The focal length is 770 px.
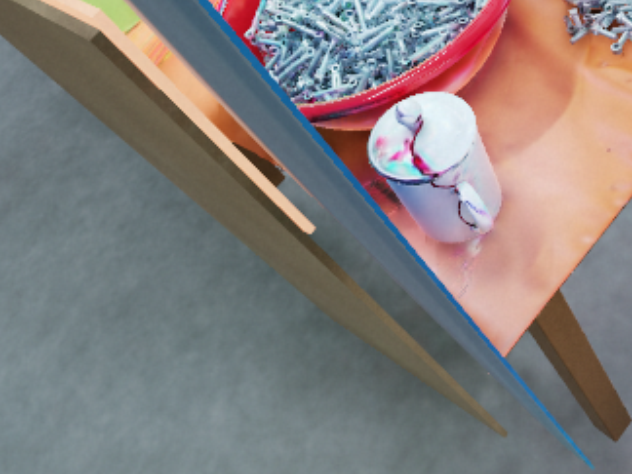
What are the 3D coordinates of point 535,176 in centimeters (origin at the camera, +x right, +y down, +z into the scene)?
(19.4, -5.3, 65.8)

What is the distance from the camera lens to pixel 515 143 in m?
0.686

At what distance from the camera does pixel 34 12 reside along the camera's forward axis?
0.606m

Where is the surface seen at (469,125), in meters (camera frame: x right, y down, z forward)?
(0.120, -0.087, 0.588)

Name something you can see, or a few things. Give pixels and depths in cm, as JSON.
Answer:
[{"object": "white mug lid", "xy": [430, 151], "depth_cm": 58.2}]

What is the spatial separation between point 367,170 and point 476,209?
0.202 meters

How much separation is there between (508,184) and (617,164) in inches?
3.88

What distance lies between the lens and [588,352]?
921 mm

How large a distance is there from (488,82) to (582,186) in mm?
165

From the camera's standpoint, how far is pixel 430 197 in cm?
60.5

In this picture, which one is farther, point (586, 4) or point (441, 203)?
point (586, 4)

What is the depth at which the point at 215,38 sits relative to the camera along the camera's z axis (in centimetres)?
22.1

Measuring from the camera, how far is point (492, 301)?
62.1 centimetres

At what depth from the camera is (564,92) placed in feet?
2.254

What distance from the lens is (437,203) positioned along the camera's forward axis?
61.1cm

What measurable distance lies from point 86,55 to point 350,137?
0.271m
